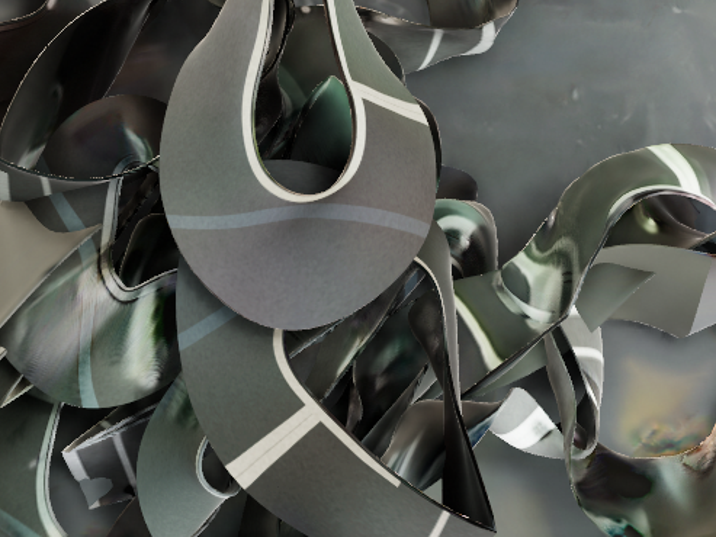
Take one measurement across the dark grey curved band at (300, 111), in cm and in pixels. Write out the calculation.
Real span ≈ 15.4 cm
Endpoints: (160, 190), (386, 64)
Span in the image = √((386 - 160)² + (190 - 64)²) = 259 px
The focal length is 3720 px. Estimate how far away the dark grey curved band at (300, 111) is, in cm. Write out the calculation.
Distance from the camera = focal length · real span / span in the image = 3720 · 15.4 / 259 = 221.2 cm
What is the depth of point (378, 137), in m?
2.119
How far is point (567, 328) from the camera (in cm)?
219.2
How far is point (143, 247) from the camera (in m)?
2.182
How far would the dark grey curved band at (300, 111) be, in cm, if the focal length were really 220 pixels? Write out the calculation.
Distance from the camera = focal length · real span / span in the image = 220 · 15.4 / 259 = 13.1 cm
